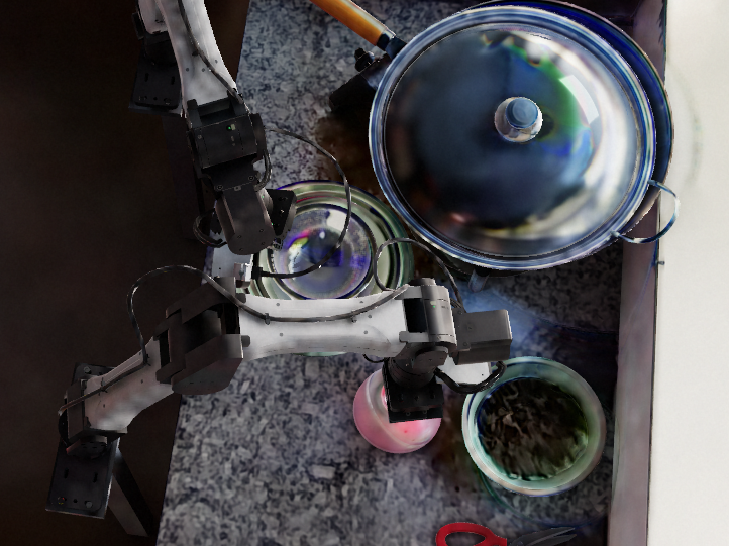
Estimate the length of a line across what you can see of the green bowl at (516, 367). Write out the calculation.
Actual size ~ 18.8 cm
Edges: (486, 475), (585, 381)
Size in pixels = sqrt((585 - 486)**2 + (475 - 381)**2) = 137 px
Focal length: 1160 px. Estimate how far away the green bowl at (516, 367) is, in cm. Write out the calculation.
Depth = focal length * actual size / size in pixels = 1160 * 18.8 / 137 = 159.2 cm
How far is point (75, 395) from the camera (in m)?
1.453
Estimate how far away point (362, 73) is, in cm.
165.0
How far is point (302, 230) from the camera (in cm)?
157.2
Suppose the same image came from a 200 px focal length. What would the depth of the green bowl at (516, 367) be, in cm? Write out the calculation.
Depth = focal length * actual size / size in pixels = 200 * 18.8 / 137 = 27.4 cm
